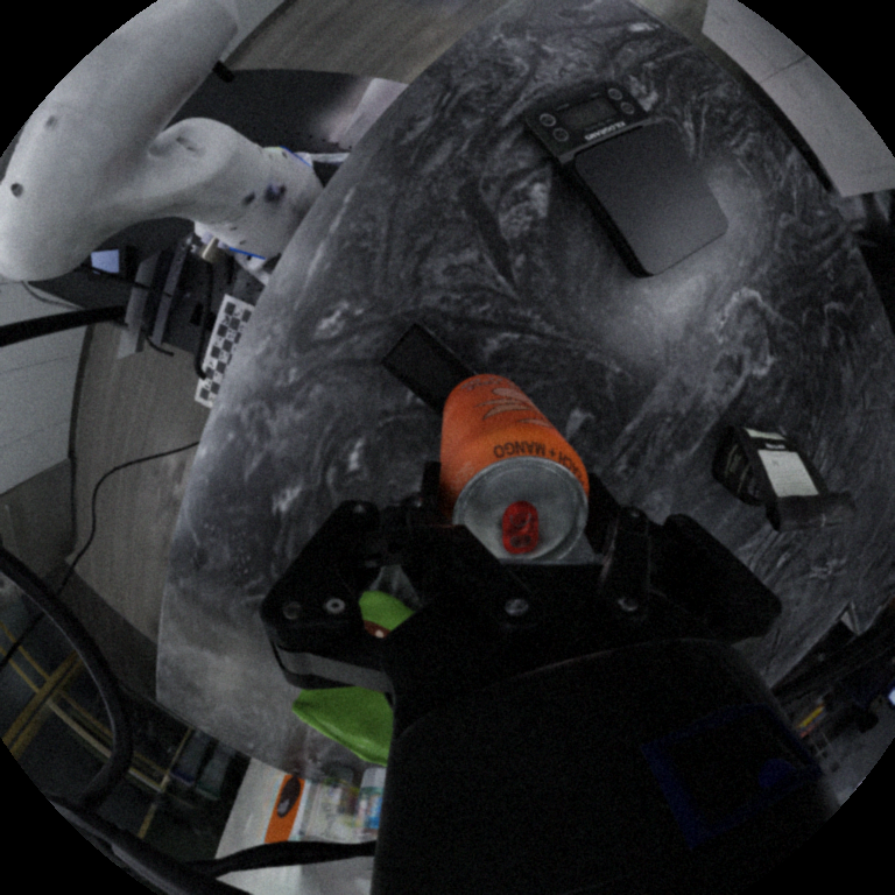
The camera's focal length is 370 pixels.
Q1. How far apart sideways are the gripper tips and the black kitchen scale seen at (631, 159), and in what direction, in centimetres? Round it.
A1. right by 13 cm

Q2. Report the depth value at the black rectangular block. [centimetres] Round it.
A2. 29 cm

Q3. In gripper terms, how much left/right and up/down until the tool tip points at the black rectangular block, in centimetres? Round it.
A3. left by 4 cm, up by 3 cm

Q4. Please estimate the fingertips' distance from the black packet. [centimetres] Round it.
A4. 32 cm

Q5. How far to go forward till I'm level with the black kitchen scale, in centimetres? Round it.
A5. 15 cm

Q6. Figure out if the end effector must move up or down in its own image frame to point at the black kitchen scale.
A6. up

